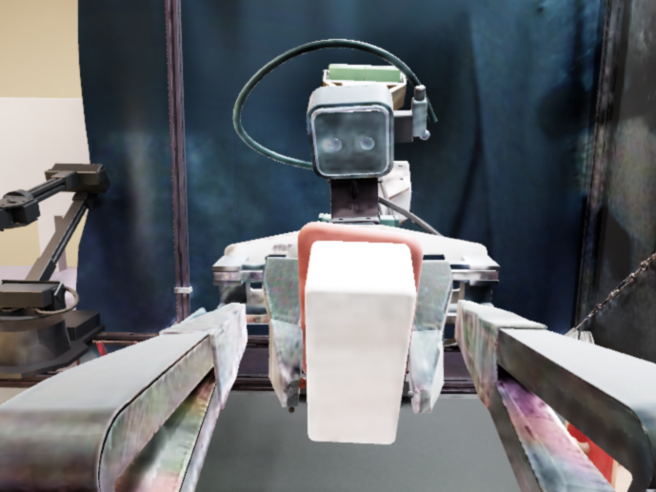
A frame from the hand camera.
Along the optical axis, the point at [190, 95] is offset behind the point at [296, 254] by 0.59 m.
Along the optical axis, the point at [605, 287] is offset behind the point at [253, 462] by 0.27 m.
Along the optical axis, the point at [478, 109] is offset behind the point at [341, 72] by 0.25 m.
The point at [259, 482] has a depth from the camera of 0.53 m.
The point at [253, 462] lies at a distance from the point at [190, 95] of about 0.62 m.
